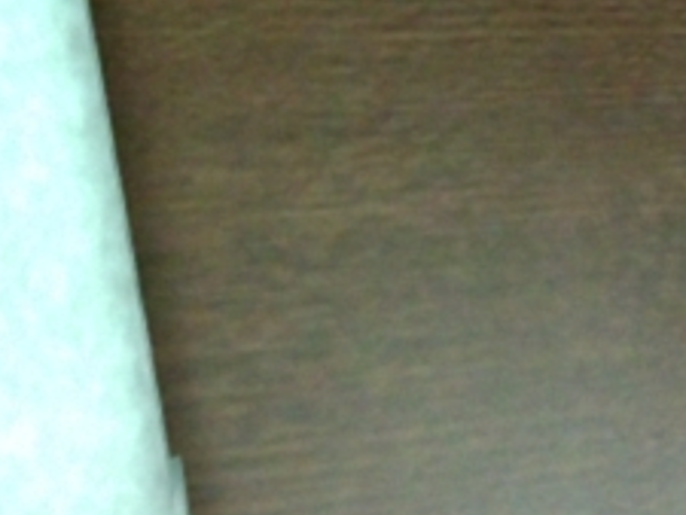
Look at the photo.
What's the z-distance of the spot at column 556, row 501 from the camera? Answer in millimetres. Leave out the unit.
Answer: 232
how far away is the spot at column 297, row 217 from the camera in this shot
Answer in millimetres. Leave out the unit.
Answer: 206
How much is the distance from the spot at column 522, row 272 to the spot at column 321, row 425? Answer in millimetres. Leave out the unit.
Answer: 34
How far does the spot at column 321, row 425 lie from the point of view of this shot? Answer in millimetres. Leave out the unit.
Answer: 213
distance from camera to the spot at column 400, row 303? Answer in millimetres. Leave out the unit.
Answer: 215
